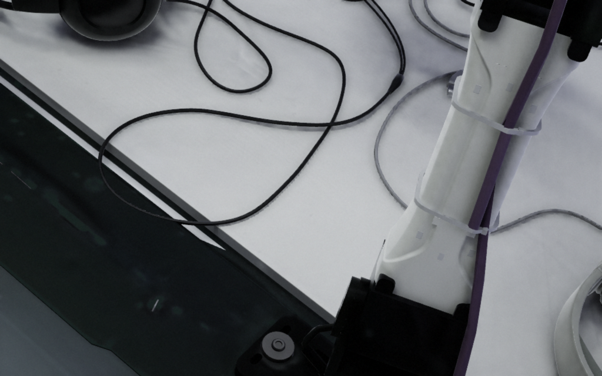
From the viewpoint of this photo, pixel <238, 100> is 96.3 centimetres away.
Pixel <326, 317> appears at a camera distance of 82.8 centimetres.
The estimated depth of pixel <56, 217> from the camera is 82.9 centimetres.
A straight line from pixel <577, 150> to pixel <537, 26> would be 48.5 centimetres long.
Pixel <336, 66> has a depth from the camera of 102.1 centimetres.
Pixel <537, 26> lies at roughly 54.8 centimetres from the camera.
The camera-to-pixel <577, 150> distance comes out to 100.7 centimetres.
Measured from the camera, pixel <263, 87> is 98.1 centimetres away.
